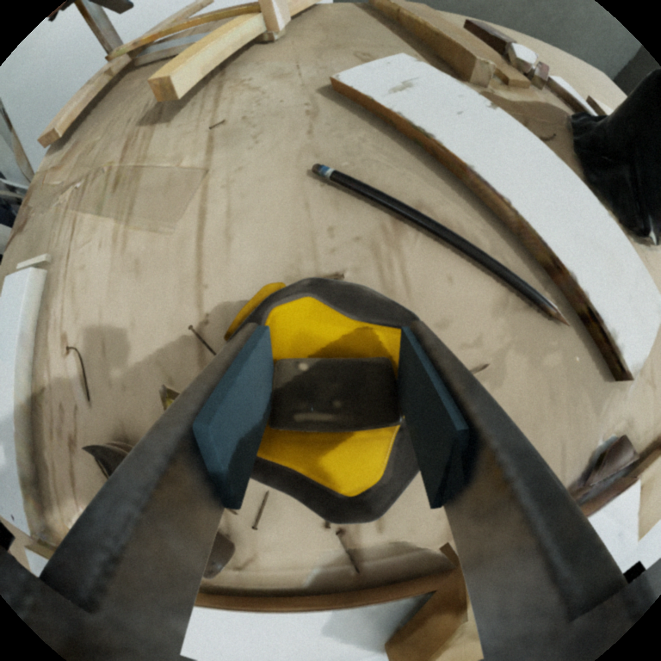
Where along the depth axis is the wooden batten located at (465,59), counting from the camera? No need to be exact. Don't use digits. eighteen centimetres
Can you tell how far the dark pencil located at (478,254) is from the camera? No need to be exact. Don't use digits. fourteen centimetres
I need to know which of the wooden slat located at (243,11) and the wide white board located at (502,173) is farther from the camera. the wooden slat
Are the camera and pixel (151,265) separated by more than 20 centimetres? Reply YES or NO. NO
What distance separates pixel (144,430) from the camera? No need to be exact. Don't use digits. thirteen centimetres
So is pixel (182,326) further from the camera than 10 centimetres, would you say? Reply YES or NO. YES
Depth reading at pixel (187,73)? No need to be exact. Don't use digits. fifteen centimetres
